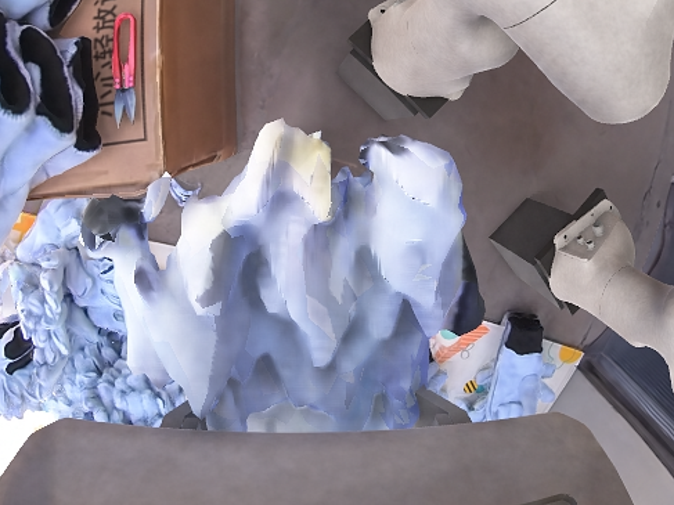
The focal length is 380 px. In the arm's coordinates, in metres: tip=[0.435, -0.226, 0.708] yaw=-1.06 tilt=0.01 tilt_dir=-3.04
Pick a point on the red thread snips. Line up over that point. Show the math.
Red thread snips: at (125, 96)
Where the gripper would land: (296, 186)
Gap right in the image ≈ -0.152 m
Gap up in the image ≈ 0.147 m
Image right, in the arm's axes = (cos(yaw), sin(yaw)) = (cos(-1.06), sin(-1.06)) = (0.489, -0.872)
Image up, in the arm's axes = (-sin(yaw), cos(yaw)) = (0.872, 0.489)
Move = gap right × image right + gap up × image up = -0.152 × (0.489, -0.872) + 0.147 × (0.872, 0.489) = (0.054, 0.204) m
New position = tip + move = (0.435, -0.226) + (0.054, 0.204) = (0.489, -0.022) m
Distance to move = √(0.054² + 0.204²) = 0.211 m
Lined up before the move (within 0.02 m)? 0.211 ≥ 0.02, so no
